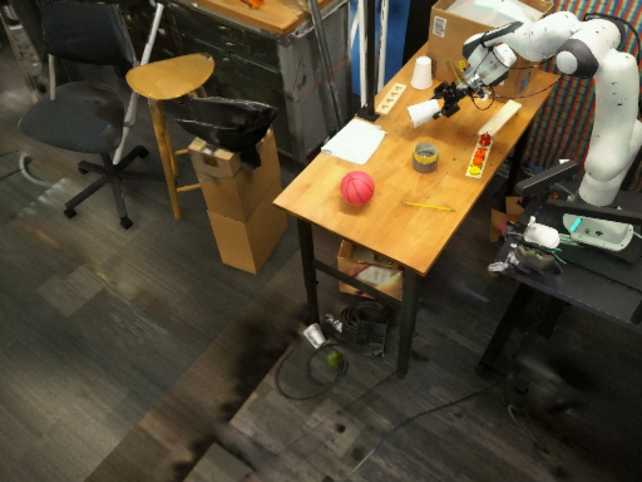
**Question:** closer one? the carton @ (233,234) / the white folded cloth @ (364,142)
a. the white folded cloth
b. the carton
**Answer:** a

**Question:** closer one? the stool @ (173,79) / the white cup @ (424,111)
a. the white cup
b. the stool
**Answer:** a

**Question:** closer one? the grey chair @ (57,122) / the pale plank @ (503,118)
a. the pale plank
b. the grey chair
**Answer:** a

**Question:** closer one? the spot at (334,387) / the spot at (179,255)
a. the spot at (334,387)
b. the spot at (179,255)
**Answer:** a

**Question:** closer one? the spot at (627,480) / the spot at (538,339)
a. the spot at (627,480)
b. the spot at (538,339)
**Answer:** a

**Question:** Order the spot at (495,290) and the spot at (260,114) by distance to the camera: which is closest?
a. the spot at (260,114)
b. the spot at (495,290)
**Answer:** a

